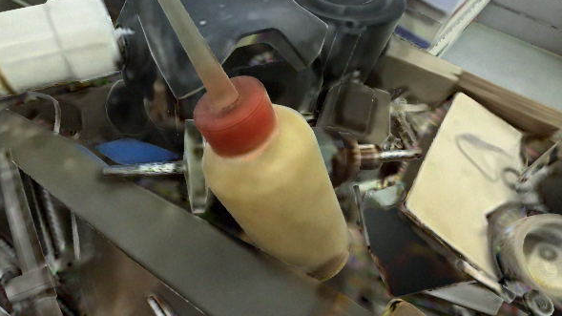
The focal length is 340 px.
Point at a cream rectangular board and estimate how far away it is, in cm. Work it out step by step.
Location: (478, 161)
Edge pixels: (423, 159), (527, 211)
Apparent span = √((527 - 423)² + (211 - 159)²) = 116 px
Real span ≈ 6.5 cm
Depth = focal length × real span / apparent span = 340 × 6.5 / 116 = 19.1 cm
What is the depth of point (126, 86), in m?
0.223
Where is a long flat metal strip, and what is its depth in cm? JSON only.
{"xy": [250, 311], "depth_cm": 13.2}
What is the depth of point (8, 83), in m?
0.189
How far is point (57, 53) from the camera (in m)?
0.189
